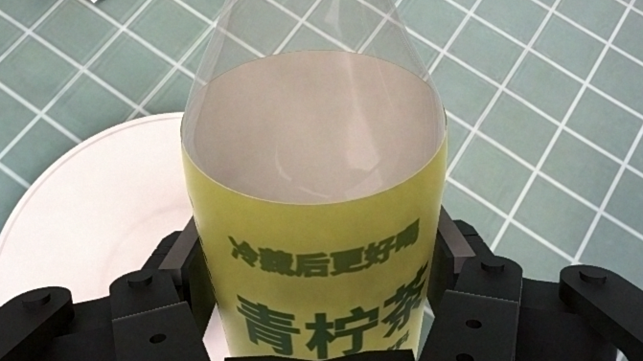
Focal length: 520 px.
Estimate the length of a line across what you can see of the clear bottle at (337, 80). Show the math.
True size ~ 4.7 cm
Opposite edges: (193, 80), (433, 80)
Apparent size = 433 - 193 = 240 px
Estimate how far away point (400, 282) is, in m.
0.11
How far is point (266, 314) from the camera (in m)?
0.11
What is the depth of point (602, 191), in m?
0.34
